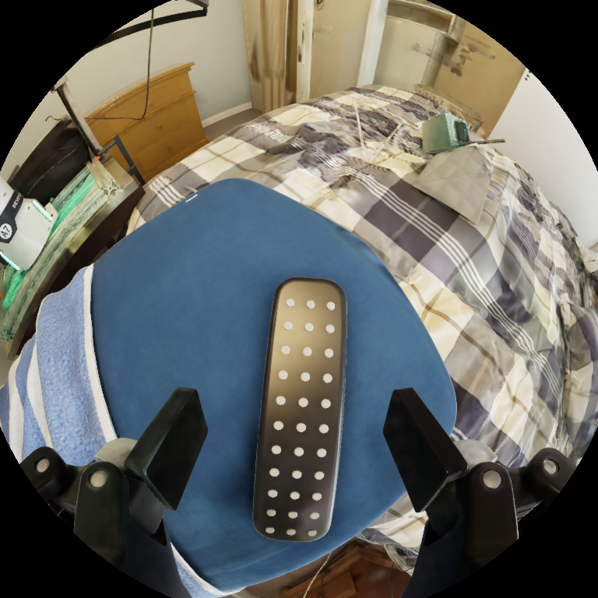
<question>Is the black remote @ (311, 374) nearer to the camera than point (187, 339), or the other way round?
[A] the black remote @ (311, 374)
[B] point (187, 339)</question>
<answer>A</answer>
<question>Next, the distance between the gray tapered panel @ (465, 192) and point (114, 473).
[A] 0.151 m
[B] 0.298 m
[C] 0.587 m
[D] 0.077 m</question>
<answer>C</answer>
<question>Report the depth value at point (114, 473).
[A] 0.150 m
[B] 0.024 m
[C] 0.082 m
[D] 0.044 m</question>
<answer>B</answer>
